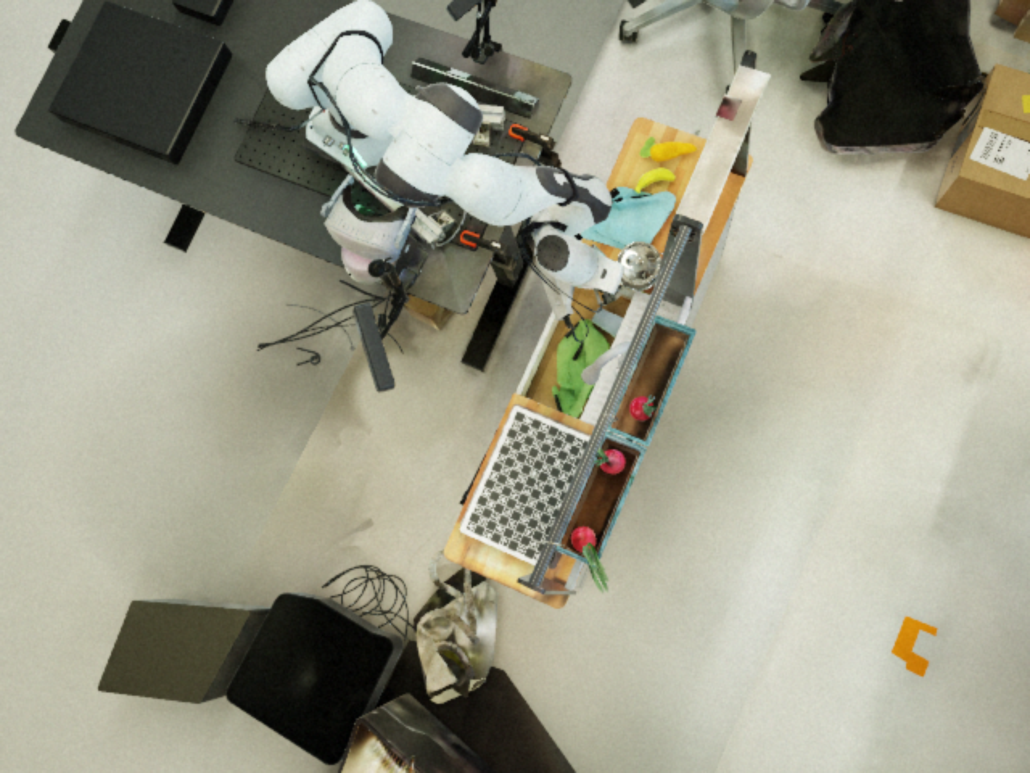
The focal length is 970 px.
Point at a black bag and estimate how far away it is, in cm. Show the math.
Location: (903, 58)
Opposite edges: (800, 77), (984, 77)
Apparent span = 984 - 800 = 184 px
Physical span: about 50.5 cm
Distance = focal length * physical span / apparent span = 970 * 50.5 / 184 = 266.2 cm
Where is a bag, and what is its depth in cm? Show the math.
Location: (469, 651)
Opposite edges: (449, 700), (458, 572)
Apparent span = sqrt((458 - 449)^2 + (700 - 572)^2) = 128 px
Physical span: about 34.0 cm
Distance = focal length * physical span / apparent span = 970 * 34.0 / 128 = 257.7 cm
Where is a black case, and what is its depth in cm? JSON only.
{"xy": [332, 665], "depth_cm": 252.1}
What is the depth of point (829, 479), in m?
2.629
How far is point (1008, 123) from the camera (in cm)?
254.6
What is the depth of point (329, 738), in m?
2.487
